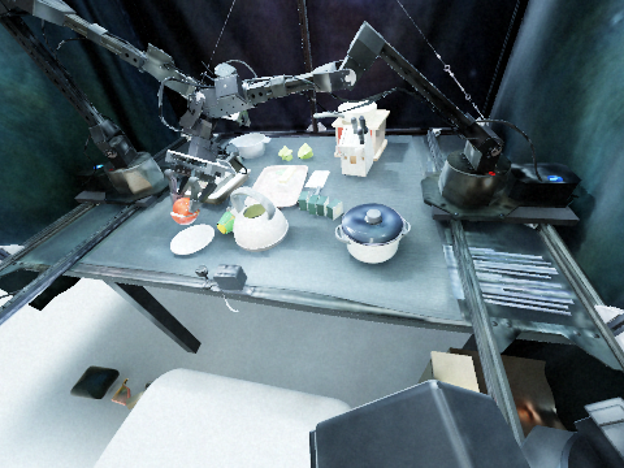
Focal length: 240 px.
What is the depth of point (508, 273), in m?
0.445
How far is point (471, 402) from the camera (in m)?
0.067
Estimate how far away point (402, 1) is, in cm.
69.8
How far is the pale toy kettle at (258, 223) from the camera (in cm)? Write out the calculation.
Physical size ≈ 13.6 cm
Opposite edges: (248, 187), (266, 249)
Size in pixels = √((266 − 248)² + (249 − 187)²) = 65 px
Depth = focal length × physical size ÷ size in pixels = 240 × 13.6 ÷ 65 = 50.2 cm
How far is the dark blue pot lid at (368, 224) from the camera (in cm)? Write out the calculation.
Physical size ≈ 12.1 cm
Opposite edges: (340, 224), (404, 224)
Size in pixels = 404 − 340 = 64 px
Depth = focal length × physical size ÷ size in pixels = 240 × 12.1 ÷ 64 = 45.4 cm
